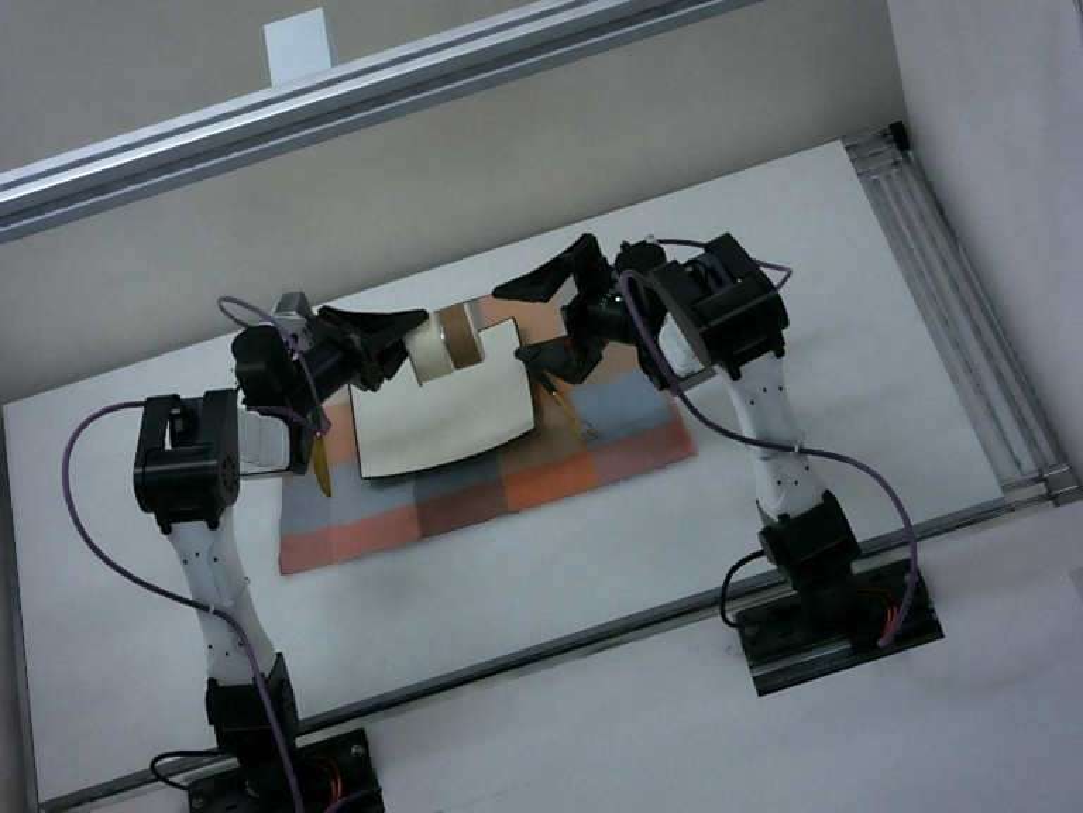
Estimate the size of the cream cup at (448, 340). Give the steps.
Physical size ≈ 8.2 cm
Opposite edges: (407, 355), (477, 331)
Size in the image = √((477 - 407)² + (355 - 331)²) = 74 px
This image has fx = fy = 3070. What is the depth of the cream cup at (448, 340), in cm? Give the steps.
Depth = focal length · physical size / size in the image = 3070 · 8.2 / 74 = 340.2 cm
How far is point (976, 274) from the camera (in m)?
3.680
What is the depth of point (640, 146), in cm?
381.1
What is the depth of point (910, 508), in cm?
333.6
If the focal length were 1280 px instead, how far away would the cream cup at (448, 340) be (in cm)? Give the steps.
Depth = focal length · physical size / size in the image = 1280 · 8.2 / 74 = 141.8 cm
